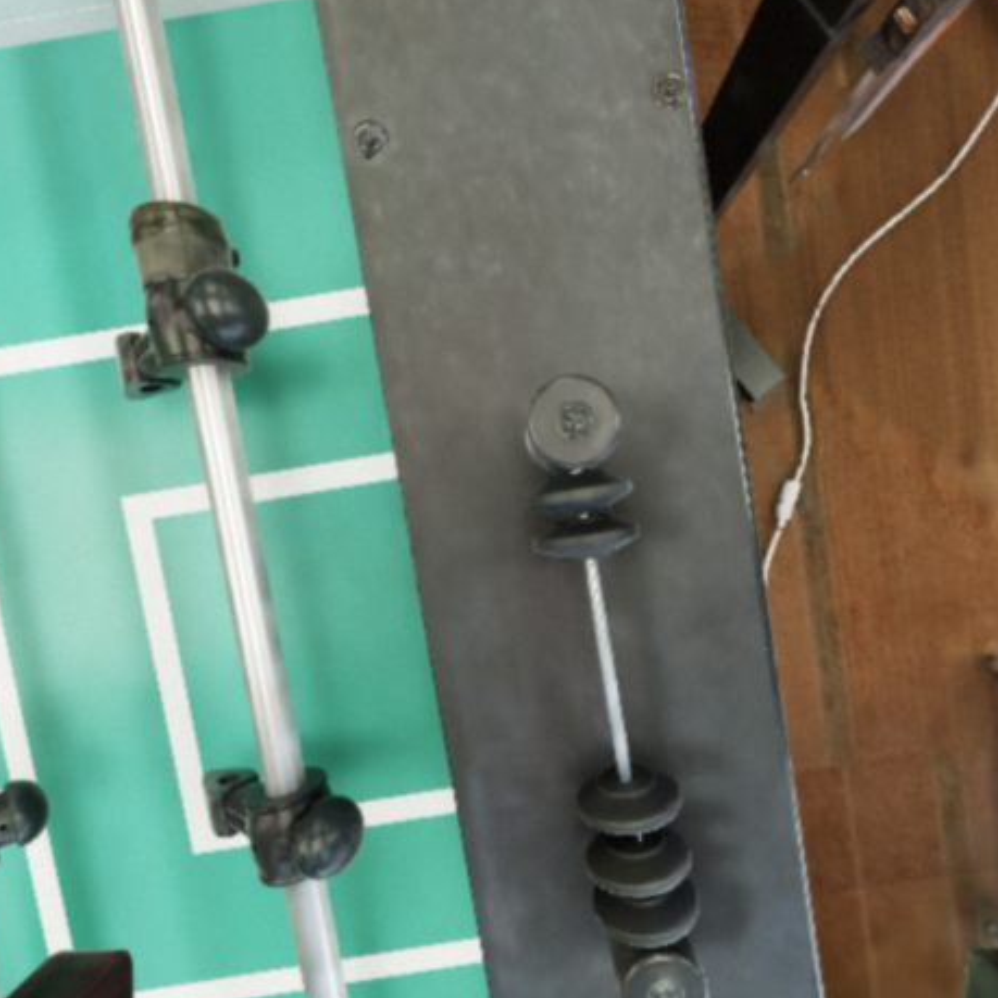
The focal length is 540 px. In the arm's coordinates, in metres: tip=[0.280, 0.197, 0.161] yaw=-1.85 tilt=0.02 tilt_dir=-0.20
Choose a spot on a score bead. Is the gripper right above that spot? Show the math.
Score bead: pixel (642, 857)
Spot straight below the gripper: (535, 661)
Gap right in the picture ≈ 0.032 m
Gap up in the picture ≈ -0.049 m
Picture right, in the arm's axes = (cos(yaw), sin(yaw)) = (cos(-1.85), sin(-1.85)) = (-0.276, -0.961)
Picture up, in the arm's axes = (-sin(yaw), cos(yaw)) = (0.961, -0.276)
Move = gap right · picture right + gap up · picture up = 0.032 · (-0.276, -0.961) + (-0.049) · (0.961, -0.276) = (-0.056, -0.017) m
Goal = tip + move = (0.280, 0.197) + (-0.056, -0.017) = (0.224, 0.180) m
Distance to move = √((-0.056)² + (-0.017)²) = 0.059 m
Lined up (within 0.02 m)? 0.059 ≥ 0.02, so no
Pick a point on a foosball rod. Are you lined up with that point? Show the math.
Foosball rod: pixel (205, 316)
Spot straight below the gripper: (535, 661)
Gap right in the picture ≈ -0.116 m
Gap up in the picture ≈ 0.119 m
Picture right, in the arm's axes = (cos(yaw), sin(yaw)) = (cos(-1.85), sin(-1.85)) = (-0.276, -0.961)
Picture up, in the arm's axes = (-sin(yaw), cos(yaw)) = (0.961, -0.276)
Move = gap right · picture right + gap up · picture up = -0.116 · (-0.276, -0.961) + 0.119 · (0.961, -0.276) = (0.146, 0.079) m
Goal = tip + move = (0.280, 0.197) + (0.146, 0.079) = (0.426, 0.276) m
Distance to move = √(0.146² + 0.079²) = 0.166 m
Lined up (within 0.02 m)? 0.166 ≥ 0.02, so no
